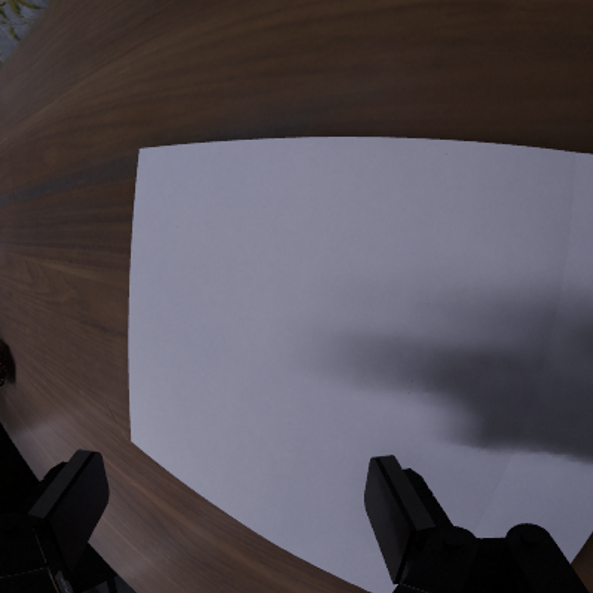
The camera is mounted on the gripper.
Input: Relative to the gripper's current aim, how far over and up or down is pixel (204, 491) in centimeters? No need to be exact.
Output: left: 3, down: 9
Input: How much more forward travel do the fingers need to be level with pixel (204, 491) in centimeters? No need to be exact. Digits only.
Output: 9
